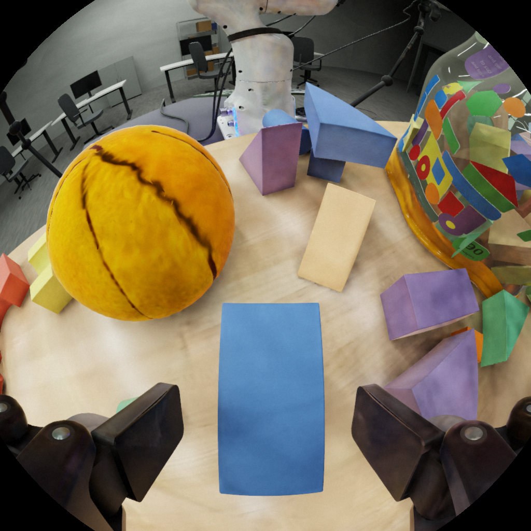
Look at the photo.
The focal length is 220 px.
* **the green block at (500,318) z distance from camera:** 11.4 cm
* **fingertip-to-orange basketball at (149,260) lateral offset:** 5.2 cm to the left
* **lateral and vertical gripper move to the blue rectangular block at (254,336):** 0.4 cm to the left, 2.6 cm up
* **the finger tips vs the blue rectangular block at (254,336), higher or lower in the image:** lower
